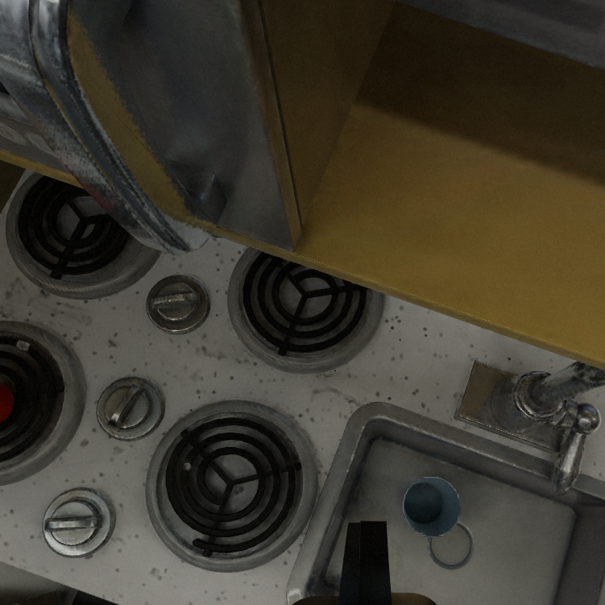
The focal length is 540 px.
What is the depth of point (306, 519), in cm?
42.8
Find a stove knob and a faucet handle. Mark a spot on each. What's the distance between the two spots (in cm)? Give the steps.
Stove knob: at (180, 302), depth ~ 45.1 cm
Faucet handle: at (582, 417), depth ~ 41.2 cm
Offset in the image plane ~ 33.2 cm
Depth offset = 45.1 - 41.2 = 3.9 cm
Straight-line distance = sqrt(offset in the image plane**2 + depth offset**2) = sqrt(33.2**2 + 3.9**2) = 33.4 cm
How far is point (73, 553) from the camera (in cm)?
41.5
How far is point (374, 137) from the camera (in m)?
0.24
